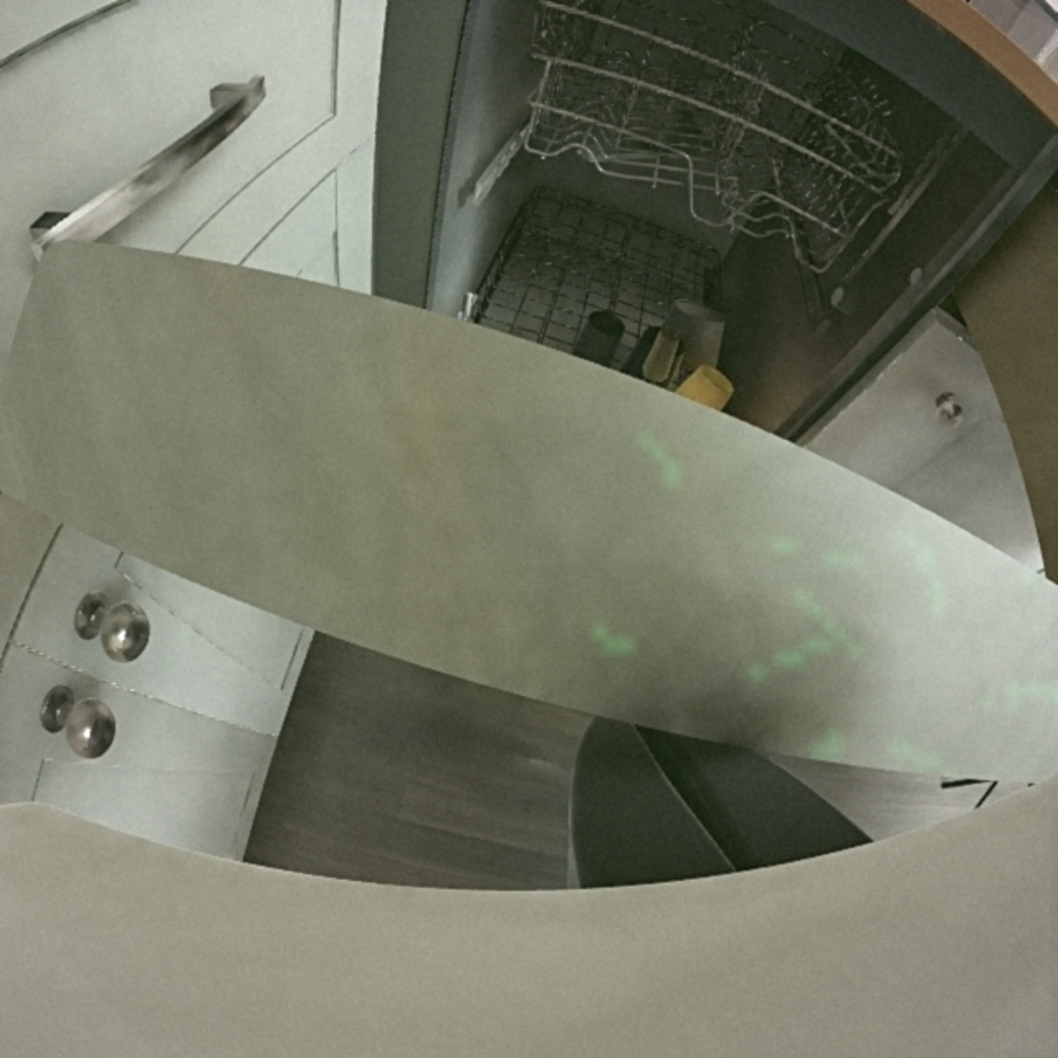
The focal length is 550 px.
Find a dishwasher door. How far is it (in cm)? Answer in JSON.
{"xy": [852, 594], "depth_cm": 9.0}
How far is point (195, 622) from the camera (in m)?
0.34
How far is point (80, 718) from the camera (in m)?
0.18
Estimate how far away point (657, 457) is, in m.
0.08
